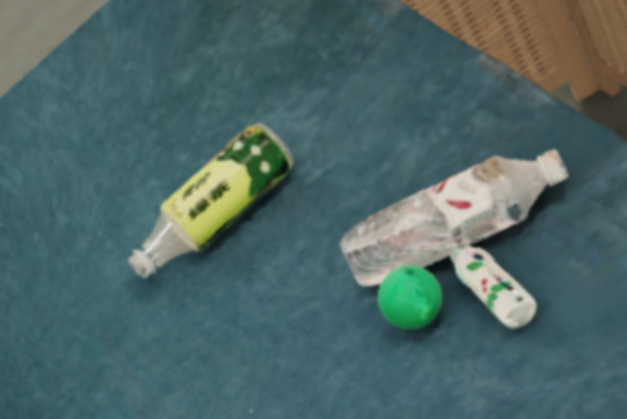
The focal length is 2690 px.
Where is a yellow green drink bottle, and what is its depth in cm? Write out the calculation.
Position in the image: (239, 174)
Edge pixels: (146, 259), (280, 138)
Size in pixels = sqrt((280 - 146)^2 + (259 - 138)^2) = 181 px
Real size ≈ 19.2 cm
Depth = focal length * real size / size in pixels = 2690 * 19.2 / 181 = 285.3 cm
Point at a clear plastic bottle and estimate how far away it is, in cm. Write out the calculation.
Position in the image: (495, 179)
Edge pixels: (348, 265), (543, 171)
Size in pixels = sqrt((543 - 348)^2 + (265 - 171)^2) = 216 px
Real size ≈ 21.4 cm
Depth = focal length * real size / size in pixels = 2690 * 21.4 / 216 = 266.5 cm
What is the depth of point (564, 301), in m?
2.630
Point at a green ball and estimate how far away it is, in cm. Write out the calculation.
Position in the image: (407, 308)
Edge pixels: (378, 297), (441, 297)
Size in pixels = 441 - 378 = 63 px
Real size ≈ 6.2 cm
Depth = focal length * real size / size in pixels = 2690 * 6.2 / 63 = 264.7 cm
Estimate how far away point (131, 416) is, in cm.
277.1
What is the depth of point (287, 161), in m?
2.840
